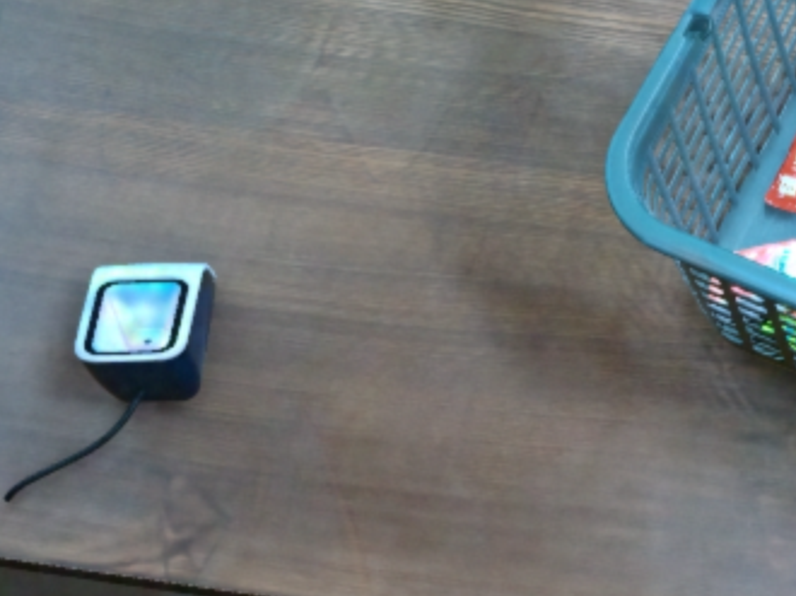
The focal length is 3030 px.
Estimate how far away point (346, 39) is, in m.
2.512
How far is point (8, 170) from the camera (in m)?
2.502
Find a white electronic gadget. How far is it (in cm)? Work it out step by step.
Position in the image: (162, 319)
Edges: (145, 263), (145, 402)
Size in the image = 402 - 263 = 139 px
True size ~ 10.9 cm
Distance = focal length * true size / size in the image = 3030 * 10.9 / 139 = 237.6 cm
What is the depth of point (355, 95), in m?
2.488
